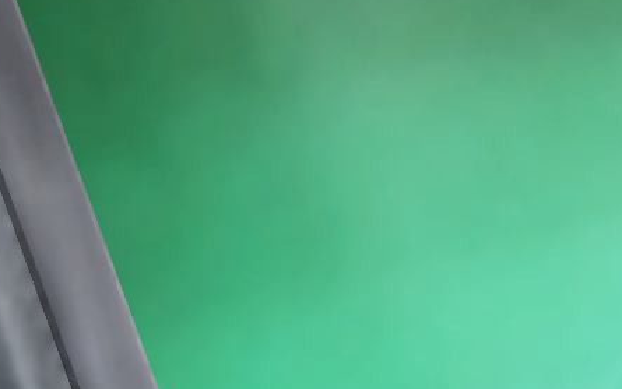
How far does the point at <27, 158> lie from the point of view of this shot?
A. 20.3 centimetres B. 32.5 centimetres C. 12.7 centimetres D. 7.9 centimetres
A
Distance from the point at <41, 251> to the point at <2, 367>?
A. 2.1 centimetres B. 3.3 centimetres
B
How far into the scene is the point at <132, 351>, counting from the camera?
A. 69.1 centimetres B. 128.2 centimetres C. 37.2 centimetres D. 20.1 centimetres
D
How far back from the lens is the point at <41, 251>?
A. 5.3 centimetres B. 10.3 centimetres C. 2.7 centimetres D. 20.0 centimetres
D
Estimate the distance that separates the point at <27, 158> and the point at <16, 11>.
A. 4.9 centimetres B. 9.6 centimetres C. 1.3 centimetres D. 2.5 centimetres
D
How far is the point at <16, 11> from me, looking through this camera?
A. 20.9 centimetres B. 5.4 centimetres C. 2.7 centimetres D. 10.6 centimetres
A
Can you estimate how far the point at <0, 94> is from the point at <132, 351>?
A. 4.6 centimetres B. 1.7 centimetres C. 7.7 centimetres D. 2.8 centimetres
A
